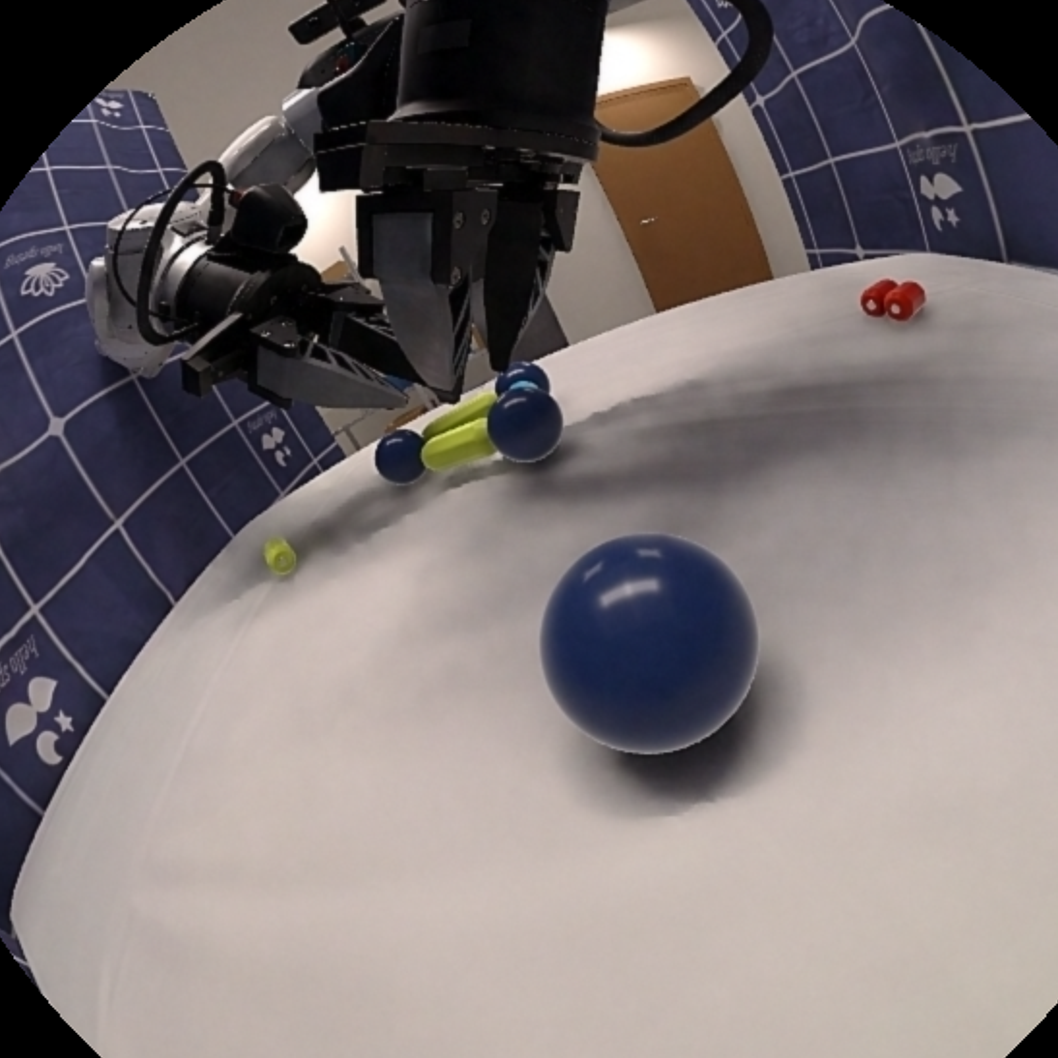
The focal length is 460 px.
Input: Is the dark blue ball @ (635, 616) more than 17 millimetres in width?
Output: Yes
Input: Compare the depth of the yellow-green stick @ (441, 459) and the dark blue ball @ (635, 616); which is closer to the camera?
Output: The dark blue ball
